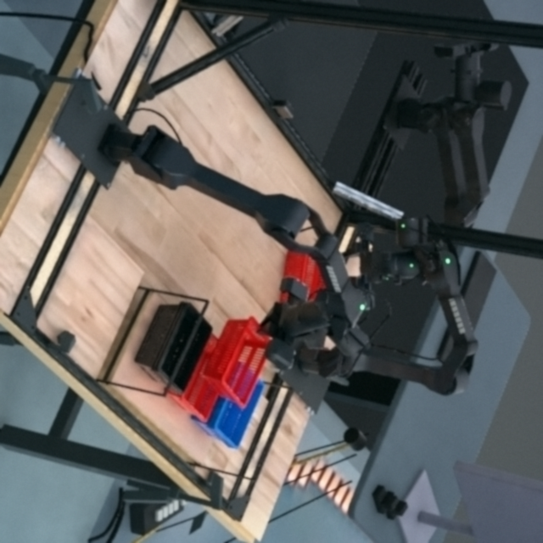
how far apart the red basket at pixel (231, 355) and the blue basket at pixel (233, 444)
In feet, please.
approx. 0.9 feet
Tell me how far into the scene the spot at pixel (174, 58) sits, measured from the camera. In feet, please.
approx. 13.1 feet
At what distance from the camera does the blue basket at pixel (233, 444) appear in feet?
approx. 13.7 feet
Which has the larger depth value, the red basket at pixel (231, 355) or the spot at pixel (8, 48)?
the spot at pixel (8, 48)
Which object lies further away from the lens, the spot at pixel (69, 455) or the spot at pixel (204, 415)?
the spot at pixel (69, 455)
What's the straight distance from the spot at pixel (69, 455) over to the spot at pixel (103, 350) in feet?
approx. 3.0 feet
